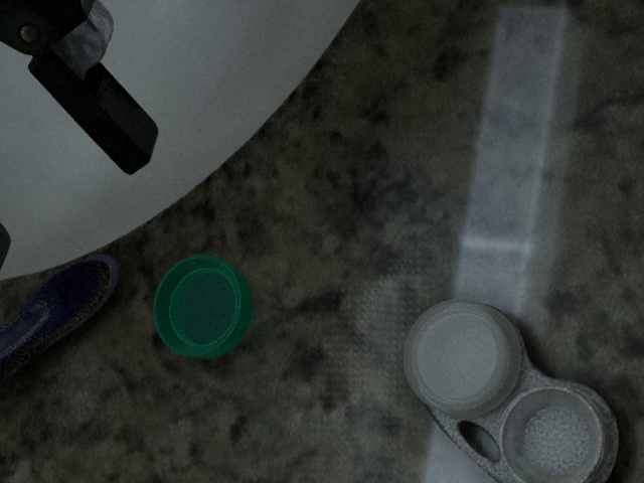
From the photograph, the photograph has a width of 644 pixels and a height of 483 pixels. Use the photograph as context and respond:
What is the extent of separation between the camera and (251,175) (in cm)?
41.8

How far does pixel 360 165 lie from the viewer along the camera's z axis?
1.316ft

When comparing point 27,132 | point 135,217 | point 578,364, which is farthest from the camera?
point 27,132

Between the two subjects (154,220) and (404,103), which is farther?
(154,220)

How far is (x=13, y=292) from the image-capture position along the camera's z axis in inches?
17.71

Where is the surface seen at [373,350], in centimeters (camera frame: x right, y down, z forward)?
(1.5, 3.1, 38.7)

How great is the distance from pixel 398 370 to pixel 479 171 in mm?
60

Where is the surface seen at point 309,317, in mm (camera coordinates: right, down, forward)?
(-4, 22, 399)

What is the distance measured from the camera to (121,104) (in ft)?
1.136

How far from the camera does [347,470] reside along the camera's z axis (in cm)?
38.3

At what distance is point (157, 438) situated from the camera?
0.414 metres

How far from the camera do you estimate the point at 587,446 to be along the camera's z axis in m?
0.346

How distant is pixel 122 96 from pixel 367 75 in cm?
8.7

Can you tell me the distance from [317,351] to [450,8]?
10.7 cm

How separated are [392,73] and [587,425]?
0.121 metres

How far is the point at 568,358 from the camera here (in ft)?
1.185

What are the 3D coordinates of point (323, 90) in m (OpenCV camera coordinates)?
(0.000, -0.046, 0.412)

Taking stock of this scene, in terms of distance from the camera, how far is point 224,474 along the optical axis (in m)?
0.401

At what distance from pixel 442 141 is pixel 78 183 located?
0.260 metres

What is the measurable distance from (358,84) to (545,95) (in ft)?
0.193

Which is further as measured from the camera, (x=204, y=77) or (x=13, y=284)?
(x=204, y=77)

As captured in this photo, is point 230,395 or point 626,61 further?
point 230,395

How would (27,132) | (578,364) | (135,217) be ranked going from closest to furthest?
(578,364) < (135,217) < (27,132)
